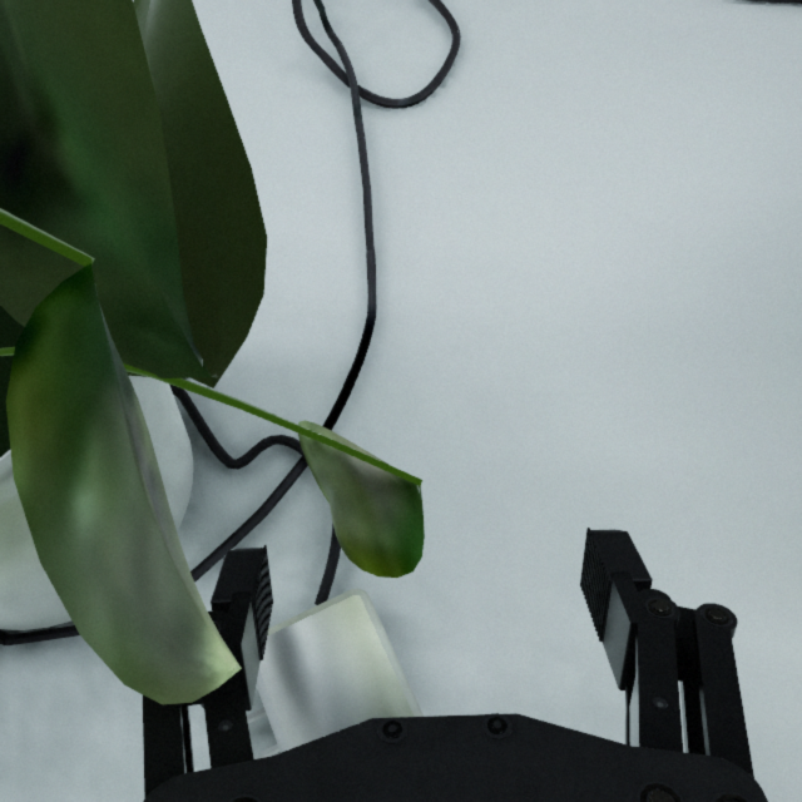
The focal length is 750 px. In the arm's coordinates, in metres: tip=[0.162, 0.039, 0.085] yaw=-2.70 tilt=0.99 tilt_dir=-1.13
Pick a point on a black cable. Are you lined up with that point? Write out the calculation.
Black cable: at (321, 9)
Spot straight below the gripper: (421, 653)
Gap right in the picture ≈ -0.039 m
Gap up in the picture ≈ 0.357 m
Picture right, in the arm's axes = (cos(yaw), sin(yaw)) = (cos(-2.70), sin(-2.70)) = (-0.904, -0.427)
Picture up, in the arm's axes = (-sin(yaw), cos(yaw)) = (0.427, -0.904)
Move = gap right × picture right + gap up × picture up = -0.039 × (-0.904, -0.427) + 0.357 × (0.427, -0.904) = (0.188, -0.306) m
Goal = tip + move = (0.162, 0.039) + (0.188, -0.306) = (0.350, -0.267) m
Length of the move = √(0.188² + (-0.306)²) = 0.359 m
Lined up (within 0.02 m)? 0.359 ≥ 0.02, so no
